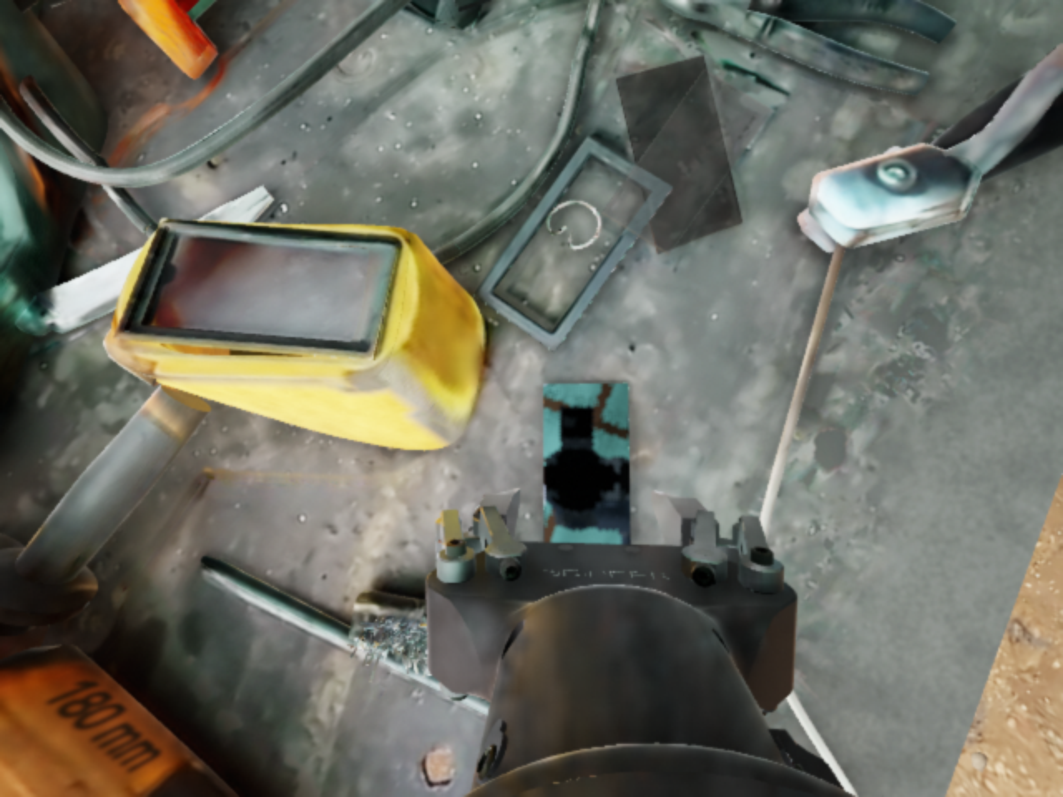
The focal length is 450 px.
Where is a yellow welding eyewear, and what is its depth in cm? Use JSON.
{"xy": [377, 342], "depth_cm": 20.1}
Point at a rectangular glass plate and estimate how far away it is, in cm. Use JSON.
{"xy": [577, 460], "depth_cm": 27.2}
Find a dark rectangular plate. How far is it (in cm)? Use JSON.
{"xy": [676, 78], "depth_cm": 27.9}
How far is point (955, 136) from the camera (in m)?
0.23
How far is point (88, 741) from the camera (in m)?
0.23
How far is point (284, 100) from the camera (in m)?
0.26
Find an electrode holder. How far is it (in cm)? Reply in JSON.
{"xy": [1012, 113], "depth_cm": 20.9}
